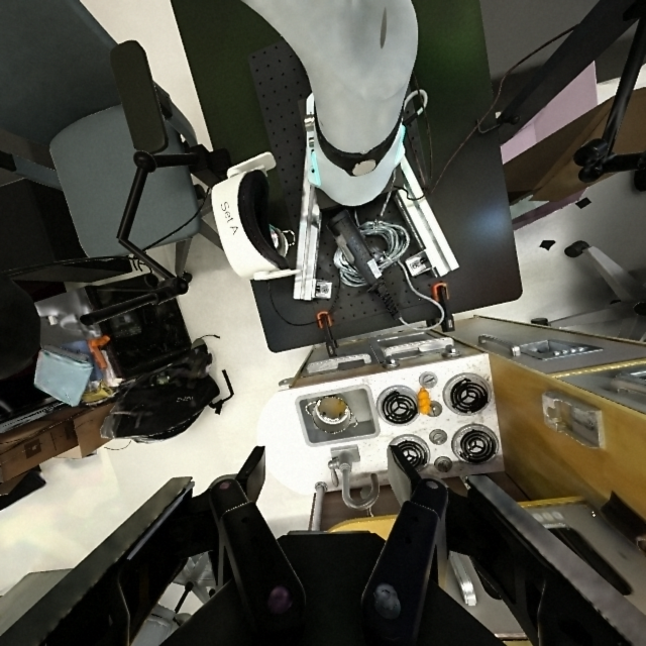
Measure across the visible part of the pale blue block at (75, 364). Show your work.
Real size ≈ 22.1 cm
Endpoints: (72, 342), (80, 399)
Size in pixels = √((80 - 72)² + (399 - 342)²) = 58 px
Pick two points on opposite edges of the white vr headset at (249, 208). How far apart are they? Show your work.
Real size ≈ 20.5 cm
Endpoints: (238, 164), (267, 279)
Size in pixels = √((267 - 238)² + (279 - 164)²) = 119 px
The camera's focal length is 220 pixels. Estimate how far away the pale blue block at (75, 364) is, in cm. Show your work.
Distance = focal length × real size / size in pixels = 220 × 22.1 / 58 = 83.8 cm
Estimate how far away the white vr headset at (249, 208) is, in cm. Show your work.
Distance = focal length × real size / size in pixels = 220 × 20.5 / 119 = 37.9 cm
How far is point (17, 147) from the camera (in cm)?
95.5
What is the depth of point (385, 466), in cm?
71.8
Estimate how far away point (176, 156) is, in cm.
42.7
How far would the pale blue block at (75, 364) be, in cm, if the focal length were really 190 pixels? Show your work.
Distance = focal length × real size / size in pixels = 190 × 22.1 / 58 = 72.4 cm
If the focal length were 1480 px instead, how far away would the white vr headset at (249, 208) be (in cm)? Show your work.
Distance = focal length × real size / size in pixels = 1480 × 20.5 / 119 = 255.0 cm
